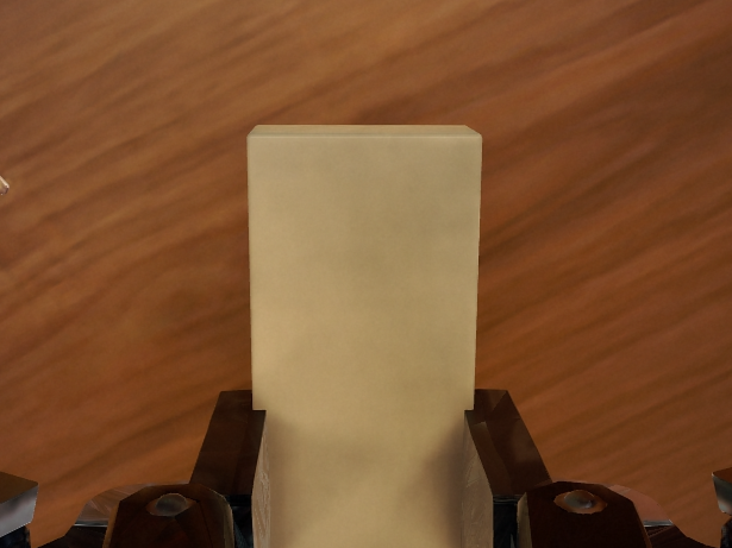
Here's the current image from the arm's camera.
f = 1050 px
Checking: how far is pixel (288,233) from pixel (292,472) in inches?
The 3D distance between pixel (288,233) and pixel (292,472) comes to 1.3 inches.
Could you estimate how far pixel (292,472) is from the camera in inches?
Pixel (292,472) appears at a camera distance of 5.4 inches.
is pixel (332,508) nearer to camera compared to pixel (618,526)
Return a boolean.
False
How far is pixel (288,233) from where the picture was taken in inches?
Pixel (288,233) has a depth from the camera of 5.1 inches.
